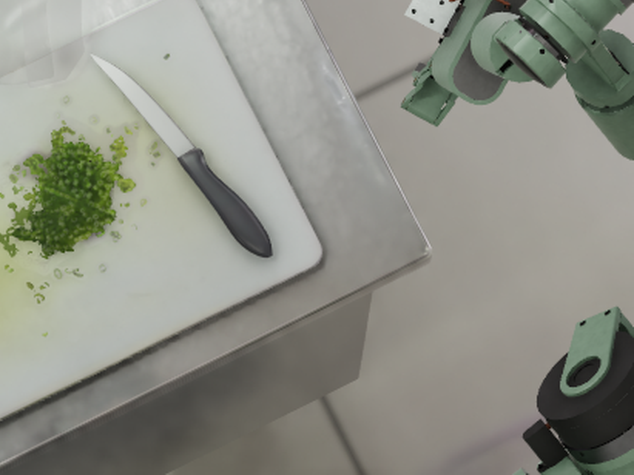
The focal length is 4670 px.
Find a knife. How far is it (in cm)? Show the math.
Location: (173, 136)
Edges: (119, 67), (269, 257)
Size in pixels = √((269 - 119)² + (257 - 67)²) = 242 px
True size ≈ 19.7 cm
Depth = focal length × true size / size in pixels = 4670 × 19.7 / 242 = 380.2 cm
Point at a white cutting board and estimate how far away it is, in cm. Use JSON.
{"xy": [40, 346], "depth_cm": 373.5}
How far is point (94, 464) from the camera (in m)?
4.19
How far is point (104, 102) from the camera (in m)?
3.77
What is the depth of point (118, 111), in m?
3.77
